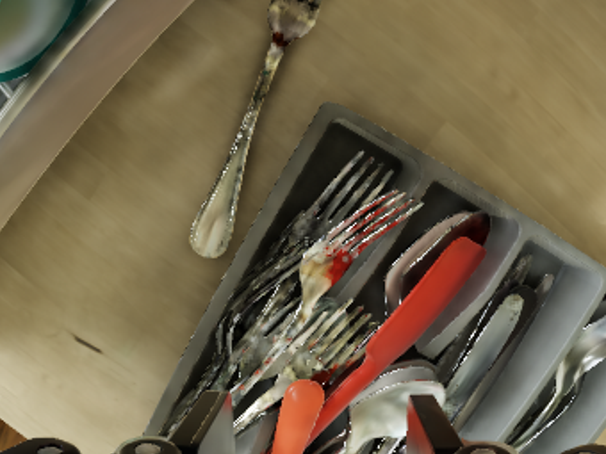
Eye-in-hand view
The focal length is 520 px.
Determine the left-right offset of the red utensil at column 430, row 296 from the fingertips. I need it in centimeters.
right 5 cm
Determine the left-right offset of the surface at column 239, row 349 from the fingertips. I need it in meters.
left 0.05 m
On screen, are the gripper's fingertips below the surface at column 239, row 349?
yes
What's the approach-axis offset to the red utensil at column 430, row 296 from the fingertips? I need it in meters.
~0.13 m
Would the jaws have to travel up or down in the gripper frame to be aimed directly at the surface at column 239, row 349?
down
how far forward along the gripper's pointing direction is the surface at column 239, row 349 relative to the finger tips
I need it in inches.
~6 in
